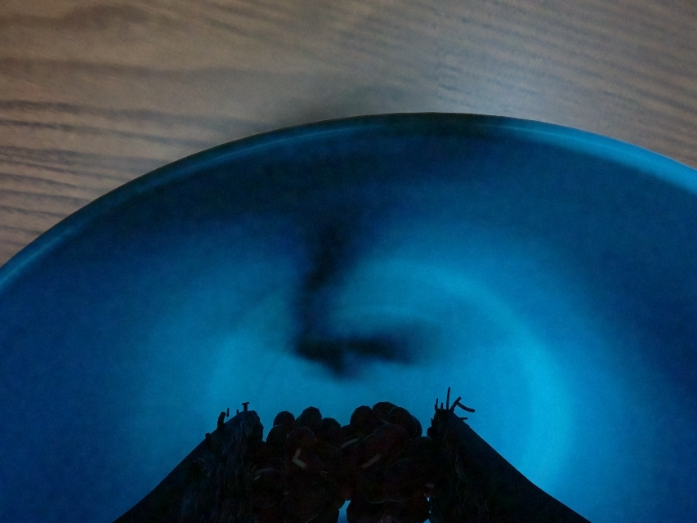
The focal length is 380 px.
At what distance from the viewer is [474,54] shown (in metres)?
0.139

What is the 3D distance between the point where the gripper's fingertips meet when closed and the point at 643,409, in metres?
0.080

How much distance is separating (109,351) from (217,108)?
0.098 m

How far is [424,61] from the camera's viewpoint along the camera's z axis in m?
0.140

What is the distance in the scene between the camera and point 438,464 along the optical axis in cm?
7.9

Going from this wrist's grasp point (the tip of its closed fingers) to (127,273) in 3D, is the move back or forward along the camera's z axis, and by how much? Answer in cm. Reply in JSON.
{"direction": "back", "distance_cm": 3.0}

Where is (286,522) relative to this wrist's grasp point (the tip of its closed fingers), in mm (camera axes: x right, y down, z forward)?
(-11, 8, -21)

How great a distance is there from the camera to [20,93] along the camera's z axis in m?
0.143

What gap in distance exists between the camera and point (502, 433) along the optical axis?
0.399ft

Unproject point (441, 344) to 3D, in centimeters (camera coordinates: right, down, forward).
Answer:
(2.9, 2.6, 11.6)

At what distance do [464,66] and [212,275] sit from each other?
118 mm

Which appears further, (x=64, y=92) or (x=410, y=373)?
(x=64, y=92)

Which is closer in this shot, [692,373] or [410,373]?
[692,373]

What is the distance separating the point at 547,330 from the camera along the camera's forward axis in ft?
0.363

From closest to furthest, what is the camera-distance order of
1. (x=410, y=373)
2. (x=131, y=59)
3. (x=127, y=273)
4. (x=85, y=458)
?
(x=127, y=273), (x=85, y=458), (x=410, y=373), (x=131, y=59)

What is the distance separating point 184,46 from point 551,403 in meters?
0.177

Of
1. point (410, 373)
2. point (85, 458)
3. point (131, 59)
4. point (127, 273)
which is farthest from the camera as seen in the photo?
point (131, 59)

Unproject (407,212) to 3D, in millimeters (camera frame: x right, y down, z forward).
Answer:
(15, -12, 93)

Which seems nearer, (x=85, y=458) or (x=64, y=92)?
(x=85, y=458)

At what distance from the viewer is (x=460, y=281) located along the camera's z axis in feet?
0.365

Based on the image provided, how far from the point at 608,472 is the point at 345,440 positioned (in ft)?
0.274

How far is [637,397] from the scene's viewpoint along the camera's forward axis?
0.099 metres

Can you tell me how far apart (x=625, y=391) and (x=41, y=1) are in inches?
9.02

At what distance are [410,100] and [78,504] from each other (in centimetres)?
15.7

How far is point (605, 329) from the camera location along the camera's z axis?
9.7 centimetres

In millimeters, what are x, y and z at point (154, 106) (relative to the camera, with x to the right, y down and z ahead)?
(-73, -59, 144)

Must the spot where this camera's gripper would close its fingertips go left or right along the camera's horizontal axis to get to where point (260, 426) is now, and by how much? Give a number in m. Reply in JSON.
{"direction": "left", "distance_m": 0.020}
